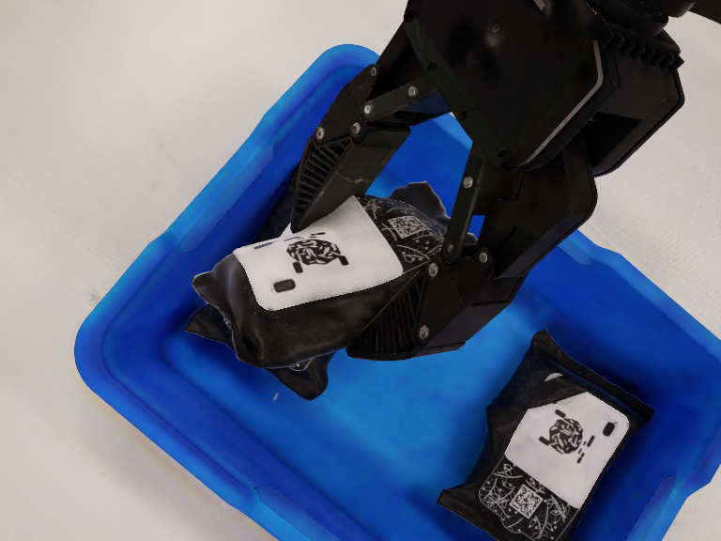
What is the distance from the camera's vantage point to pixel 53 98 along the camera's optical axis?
1.417 feet

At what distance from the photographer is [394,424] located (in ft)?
1.43

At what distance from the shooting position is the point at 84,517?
39.9cm

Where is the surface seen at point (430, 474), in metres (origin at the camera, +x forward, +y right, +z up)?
(0.436, 0.044, -0.129)

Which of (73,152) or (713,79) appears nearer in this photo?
(73,152)

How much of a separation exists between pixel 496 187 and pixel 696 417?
0.831 feet

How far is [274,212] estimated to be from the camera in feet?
1.36

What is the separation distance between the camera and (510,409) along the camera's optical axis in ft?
1.40

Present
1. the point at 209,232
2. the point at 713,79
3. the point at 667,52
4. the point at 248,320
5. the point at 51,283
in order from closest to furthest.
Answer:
1. the point at 667,52
2. the point at 248,320
3. the point at 209,232
4. the point at 51,283
5. the point at 713,79

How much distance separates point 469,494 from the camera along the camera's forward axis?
1.351 feet

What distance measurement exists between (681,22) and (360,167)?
1.173 feet

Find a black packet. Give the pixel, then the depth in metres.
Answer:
[330, 288], 0.290 metres

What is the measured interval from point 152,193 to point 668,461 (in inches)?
13.83

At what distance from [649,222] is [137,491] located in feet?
1.26

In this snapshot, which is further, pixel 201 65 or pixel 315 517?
pixel 201 65

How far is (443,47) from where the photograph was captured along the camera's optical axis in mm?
229

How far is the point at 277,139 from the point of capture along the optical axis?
0.38m

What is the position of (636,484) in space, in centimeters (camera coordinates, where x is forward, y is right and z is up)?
(41.1, 16.5, -12.7)
